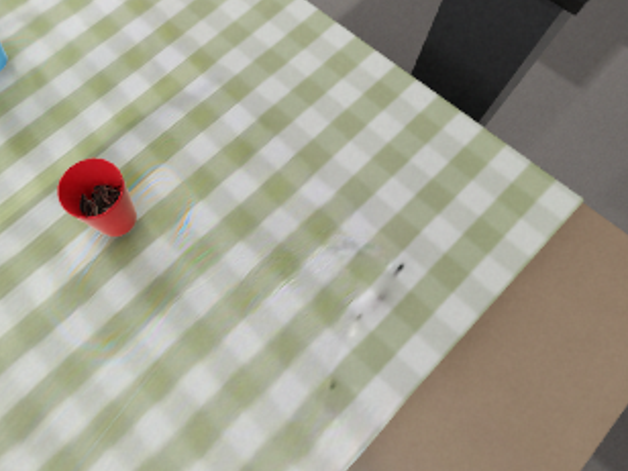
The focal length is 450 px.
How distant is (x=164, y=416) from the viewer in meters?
0.436

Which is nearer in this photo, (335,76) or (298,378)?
(298,378)

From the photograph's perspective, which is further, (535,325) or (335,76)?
(335,76)

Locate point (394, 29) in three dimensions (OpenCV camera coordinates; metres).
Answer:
(0.258, -0.703, 1.619)

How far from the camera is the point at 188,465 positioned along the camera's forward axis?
0.423m

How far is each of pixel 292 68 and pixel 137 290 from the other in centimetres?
34.5

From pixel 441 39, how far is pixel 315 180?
0.343 m

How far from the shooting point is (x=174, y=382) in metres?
0.448

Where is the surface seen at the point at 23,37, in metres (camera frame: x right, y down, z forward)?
(-0.402, -0.271, 0.579)

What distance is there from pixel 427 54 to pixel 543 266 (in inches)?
15.67

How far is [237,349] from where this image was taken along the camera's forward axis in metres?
0.466

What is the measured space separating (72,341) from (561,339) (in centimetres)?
51.8

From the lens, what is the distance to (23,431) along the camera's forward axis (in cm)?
41.6

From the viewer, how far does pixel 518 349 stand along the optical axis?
498 millimetres

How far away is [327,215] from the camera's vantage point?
528 mm

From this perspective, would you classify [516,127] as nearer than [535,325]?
No

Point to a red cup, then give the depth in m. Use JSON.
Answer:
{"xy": [113, 219], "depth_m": 0.441}

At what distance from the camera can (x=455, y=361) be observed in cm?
48.7
